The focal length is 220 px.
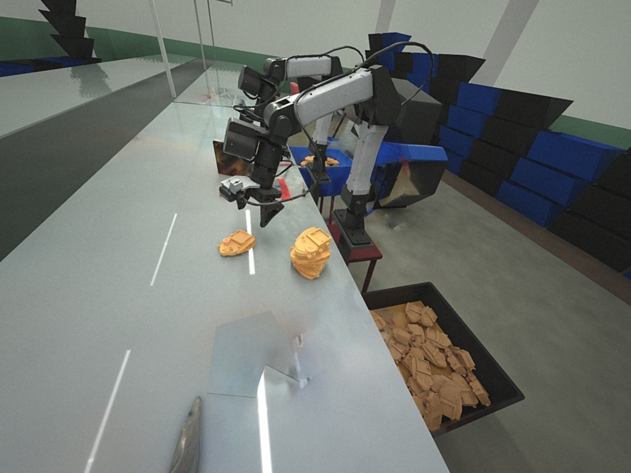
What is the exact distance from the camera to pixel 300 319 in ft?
1.598

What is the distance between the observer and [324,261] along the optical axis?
0.549 metres

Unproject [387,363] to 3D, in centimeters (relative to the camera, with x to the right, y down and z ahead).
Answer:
(14.6, 25.8, 43.9)

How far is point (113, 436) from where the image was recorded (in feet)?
1.023

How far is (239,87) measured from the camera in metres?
0.738

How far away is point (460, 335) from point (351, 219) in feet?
2.270

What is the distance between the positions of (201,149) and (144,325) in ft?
3.281

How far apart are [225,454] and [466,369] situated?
906 millimetres

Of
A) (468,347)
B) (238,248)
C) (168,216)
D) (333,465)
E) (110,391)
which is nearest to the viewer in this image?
(333,465)

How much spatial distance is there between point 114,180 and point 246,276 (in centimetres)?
71.1

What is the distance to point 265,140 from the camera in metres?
0.480

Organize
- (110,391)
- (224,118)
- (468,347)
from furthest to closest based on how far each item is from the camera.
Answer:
(224,118) → (468,347) → (110,391)

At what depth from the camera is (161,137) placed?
121.3 centimetres

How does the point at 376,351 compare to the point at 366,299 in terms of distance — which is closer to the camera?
the point at 376,351

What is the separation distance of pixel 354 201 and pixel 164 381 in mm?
598

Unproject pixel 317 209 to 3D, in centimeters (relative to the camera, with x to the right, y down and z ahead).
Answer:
(0.7, -10.8, 85.1)

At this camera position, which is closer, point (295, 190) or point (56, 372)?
point (56, 372)

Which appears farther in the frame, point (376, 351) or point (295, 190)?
point (295, 190)

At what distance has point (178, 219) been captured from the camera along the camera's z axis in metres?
0.693

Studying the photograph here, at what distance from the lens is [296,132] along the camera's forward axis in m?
0.473

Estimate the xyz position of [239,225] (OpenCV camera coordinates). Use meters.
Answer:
(-0.251, -0.036, 0.712)

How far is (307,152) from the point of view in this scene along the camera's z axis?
5.366 feet

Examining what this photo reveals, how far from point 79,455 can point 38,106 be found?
2.049 metres
